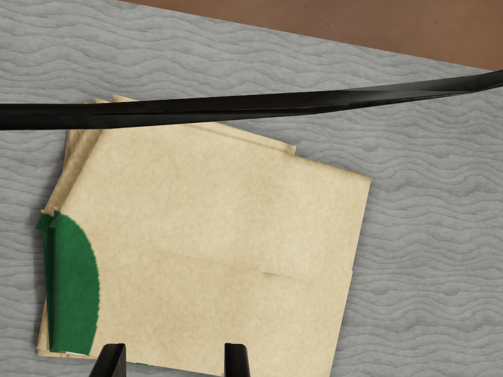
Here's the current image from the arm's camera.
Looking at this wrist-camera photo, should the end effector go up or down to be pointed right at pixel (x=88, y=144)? Go up to aim at pixel (x=88, y=144).
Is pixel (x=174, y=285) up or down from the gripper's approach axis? It's down in the gripper's frame.
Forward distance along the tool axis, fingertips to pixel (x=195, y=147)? Roughly 19.2 cm.
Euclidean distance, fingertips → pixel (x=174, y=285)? It's 18.9 cm.
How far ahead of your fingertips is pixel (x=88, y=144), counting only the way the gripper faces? Roughly 18.5 cm ahead of the tips.
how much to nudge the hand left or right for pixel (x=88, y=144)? For pixel (x=88, y=144): 6.8 cm to the left.
